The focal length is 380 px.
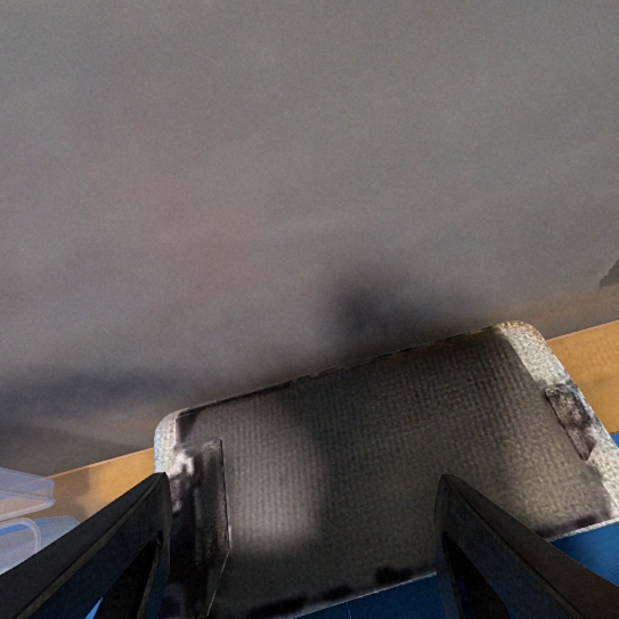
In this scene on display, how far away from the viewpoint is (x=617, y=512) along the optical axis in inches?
4.18

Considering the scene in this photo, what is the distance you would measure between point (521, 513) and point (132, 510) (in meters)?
0.108

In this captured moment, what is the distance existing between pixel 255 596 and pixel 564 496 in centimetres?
9.8

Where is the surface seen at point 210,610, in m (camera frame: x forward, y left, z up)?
(0.107, 0.029, -0.089)

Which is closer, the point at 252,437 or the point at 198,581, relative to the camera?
the point at 198,581

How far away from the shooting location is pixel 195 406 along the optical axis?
0.145 metres

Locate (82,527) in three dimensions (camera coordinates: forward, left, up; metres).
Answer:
(0.063, 0.038, -0.037)

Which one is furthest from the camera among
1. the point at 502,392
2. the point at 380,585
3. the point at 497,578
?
the point at 502,392

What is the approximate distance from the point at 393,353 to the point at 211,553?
9.1 centimetres

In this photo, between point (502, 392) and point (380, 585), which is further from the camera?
point (502, 392)

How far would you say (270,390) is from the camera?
0.468 ft

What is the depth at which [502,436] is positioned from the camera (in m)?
0.122

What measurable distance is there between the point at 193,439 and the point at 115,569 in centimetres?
7.5

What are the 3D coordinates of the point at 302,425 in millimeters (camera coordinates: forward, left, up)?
(134, 2, -43)

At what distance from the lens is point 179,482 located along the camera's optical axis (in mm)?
127

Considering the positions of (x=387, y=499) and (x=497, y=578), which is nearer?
(x=497, y=578)

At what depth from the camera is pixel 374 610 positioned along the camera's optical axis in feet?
0.364

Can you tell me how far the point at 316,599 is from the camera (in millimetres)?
105

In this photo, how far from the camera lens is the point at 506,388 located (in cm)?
13.1

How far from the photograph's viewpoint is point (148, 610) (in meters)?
0.072

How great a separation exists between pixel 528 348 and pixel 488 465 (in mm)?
48

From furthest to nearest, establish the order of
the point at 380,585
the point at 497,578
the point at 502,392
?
1. the point at 502,392
2. the point at 380,585
3. the point at 497,578

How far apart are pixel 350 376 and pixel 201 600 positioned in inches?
3.28
